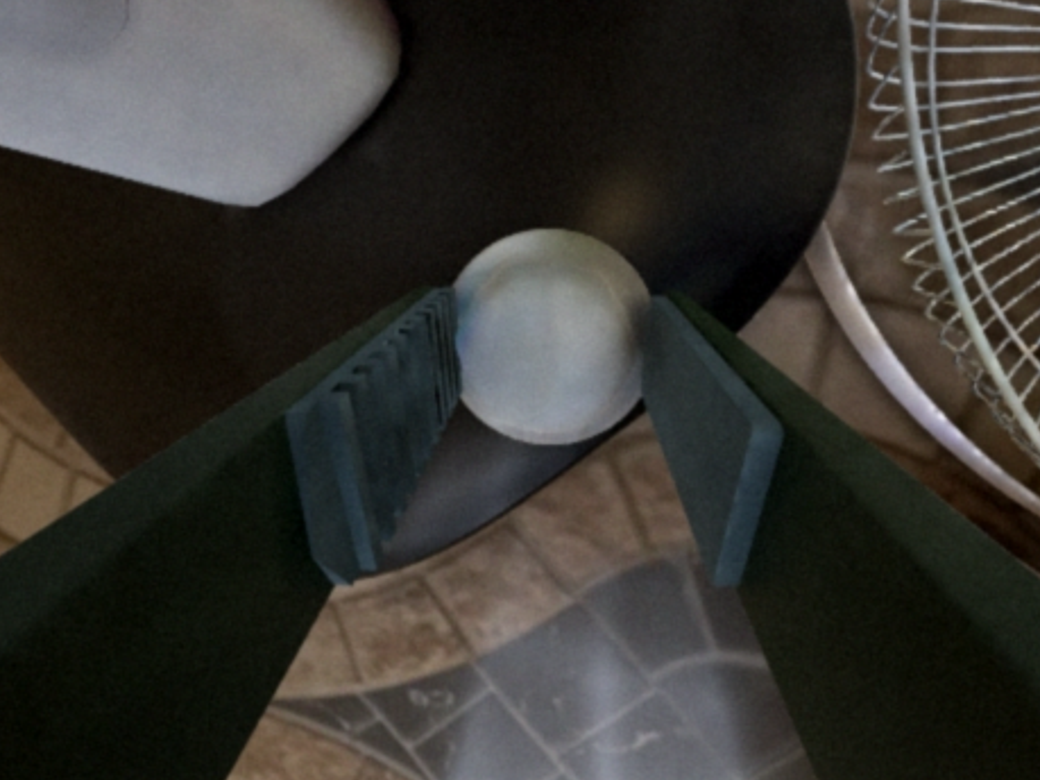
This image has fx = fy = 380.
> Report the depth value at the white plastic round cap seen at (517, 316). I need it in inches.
Depth: 2.7 inches.
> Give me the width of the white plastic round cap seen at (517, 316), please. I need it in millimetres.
I'd put it at 40 millimetres.
